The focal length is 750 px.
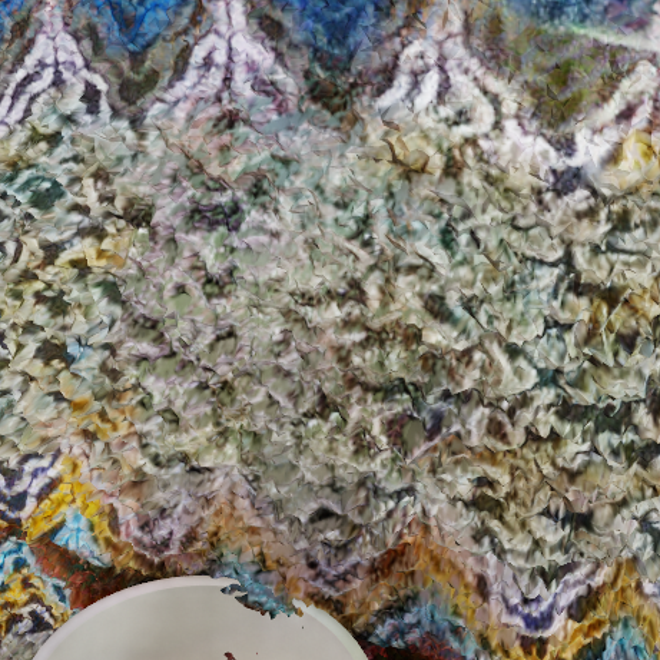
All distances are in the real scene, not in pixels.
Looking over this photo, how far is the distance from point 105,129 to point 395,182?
2.35 inches

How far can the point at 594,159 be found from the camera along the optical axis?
0.404ft

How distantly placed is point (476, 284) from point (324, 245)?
29mm

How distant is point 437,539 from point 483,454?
0.074 feet

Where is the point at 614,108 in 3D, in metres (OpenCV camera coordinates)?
(0.052, -0.038, 0.122)

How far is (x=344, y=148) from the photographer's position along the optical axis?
133mm

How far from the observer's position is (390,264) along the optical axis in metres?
0.139

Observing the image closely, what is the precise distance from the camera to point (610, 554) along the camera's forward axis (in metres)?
0.140

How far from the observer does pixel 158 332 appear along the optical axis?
6.13 inches

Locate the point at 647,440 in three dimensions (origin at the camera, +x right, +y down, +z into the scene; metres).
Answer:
(0.062, 0.022, 0.135)

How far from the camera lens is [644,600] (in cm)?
14.3

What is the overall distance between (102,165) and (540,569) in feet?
0.410

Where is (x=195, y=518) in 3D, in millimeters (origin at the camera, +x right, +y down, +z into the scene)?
(-30, 44, 165)

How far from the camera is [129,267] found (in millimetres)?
152

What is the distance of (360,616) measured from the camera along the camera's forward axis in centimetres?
15.9

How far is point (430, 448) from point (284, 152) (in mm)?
64

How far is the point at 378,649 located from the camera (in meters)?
0.166

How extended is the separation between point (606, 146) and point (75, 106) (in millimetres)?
106
